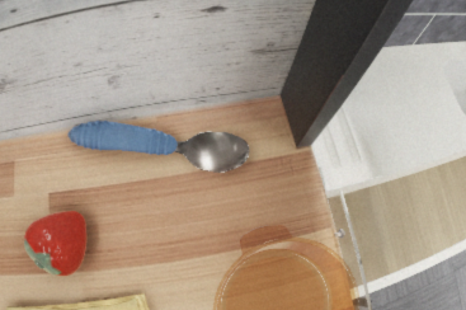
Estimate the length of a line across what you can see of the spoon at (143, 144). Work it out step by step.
True size ≈ 13.4 cm
Edges: (68, 137), (248, 155)
Size in the image = √((248 − 68)² + (155 − 137)²) = 181 px
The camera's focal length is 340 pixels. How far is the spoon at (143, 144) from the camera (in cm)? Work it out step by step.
Distance = focal length × true size ÷ size in the image = 340 × 13.4 ÷ 181 = 25.2 cm
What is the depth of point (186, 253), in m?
0.215
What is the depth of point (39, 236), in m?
0.181
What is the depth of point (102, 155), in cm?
24.5
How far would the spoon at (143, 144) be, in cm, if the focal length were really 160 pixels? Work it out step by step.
Distance = focal length × true size ÷ size in the image = 160 × 13.4 ÷ 181 = 11.8 cm
